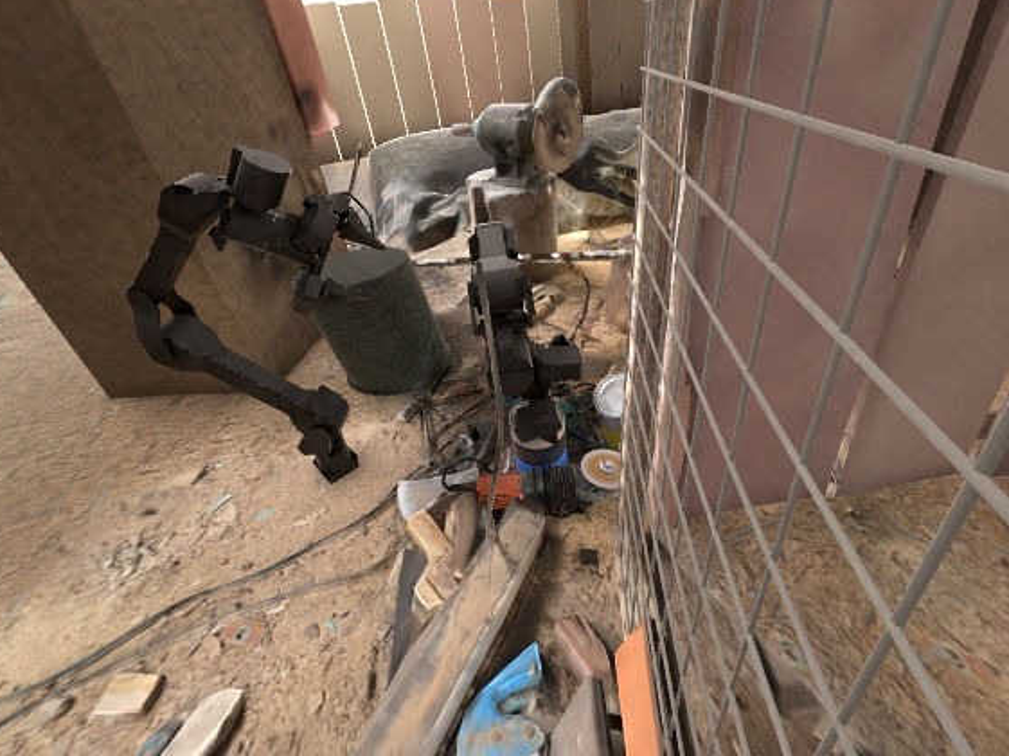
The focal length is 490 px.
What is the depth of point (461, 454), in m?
0.89
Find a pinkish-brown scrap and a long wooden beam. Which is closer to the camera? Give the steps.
Pinkish-brown scrap: pixel (576, 641), depth ≈ 62.7 cm
Long wooden beam: pixel (427, 706), depth ≈ 54.0 cm
Compare the depths: 54.0 < 62.7
Answer: long wooden beam
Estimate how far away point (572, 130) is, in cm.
131.0
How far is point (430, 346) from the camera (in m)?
1.12
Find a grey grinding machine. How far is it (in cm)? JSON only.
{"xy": [520, 166], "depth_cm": 133.6}
